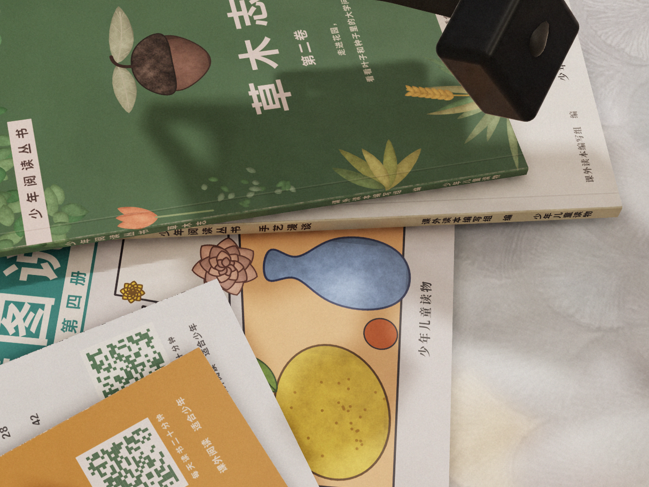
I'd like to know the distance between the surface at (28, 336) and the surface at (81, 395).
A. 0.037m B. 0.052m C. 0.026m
A
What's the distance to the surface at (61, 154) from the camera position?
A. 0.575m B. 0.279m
A
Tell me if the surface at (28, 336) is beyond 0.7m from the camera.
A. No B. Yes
A
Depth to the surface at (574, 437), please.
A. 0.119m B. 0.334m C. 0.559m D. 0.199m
C
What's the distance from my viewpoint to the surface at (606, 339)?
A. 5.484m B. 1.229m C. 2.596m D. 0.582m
D
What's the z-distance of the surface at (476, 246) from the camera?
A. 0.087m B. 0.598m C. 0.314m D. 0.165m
B
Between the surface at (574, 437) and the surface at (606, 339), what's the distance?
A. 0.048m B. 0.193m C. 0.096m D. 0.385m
A
